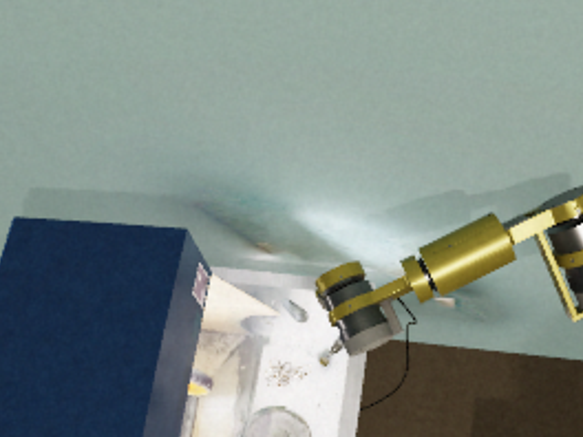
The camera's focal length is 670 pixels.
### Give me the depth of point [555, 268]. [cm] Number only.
77.5

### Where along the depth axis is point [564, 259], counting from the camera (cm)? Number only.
76.7

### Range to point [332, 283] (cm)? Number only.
80.4

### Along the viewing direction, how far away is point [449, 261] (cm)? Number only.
77.1

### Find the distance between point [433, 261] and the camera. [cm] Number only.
77.6

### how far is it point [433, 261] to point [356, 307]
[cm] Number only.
10.7

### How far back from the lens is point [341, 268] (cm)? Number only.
80.7

